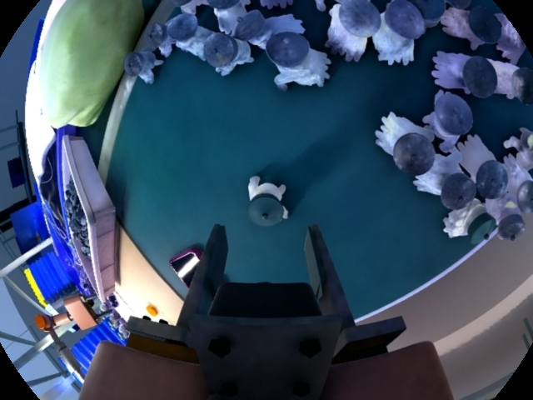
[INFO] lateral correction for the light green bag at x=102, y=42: Left.
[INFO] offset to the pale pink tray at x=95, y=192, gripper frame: 12.0 inches to the left, 1.8 inches down, 5.8 inches forward.
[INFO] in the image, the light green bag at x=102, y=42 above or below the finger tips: Above.
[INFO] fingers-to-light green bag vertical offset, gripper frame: 7.3 inches up.
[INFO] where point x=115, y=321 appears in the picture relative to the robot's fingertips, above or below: Below.
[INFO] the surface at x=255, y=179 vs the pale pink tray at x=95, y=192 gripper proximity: The surface at x=255, y=179.
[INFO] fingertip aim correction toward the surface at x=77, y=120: 13.7 inches to the left, 3.4 inches up.
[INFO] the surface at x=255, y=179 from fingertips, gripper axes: 0.4 inches to the left, 0.5 inches up, 2.4 inches forward.
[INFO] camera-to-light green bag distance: 6.0 inches.
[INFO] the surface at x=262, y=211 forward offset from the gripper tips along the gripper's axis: 1.0 inches.
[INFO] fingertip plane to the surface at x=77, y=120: 7.4 inches.
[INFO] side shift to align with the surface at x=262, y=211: 0.1 inches to the left.
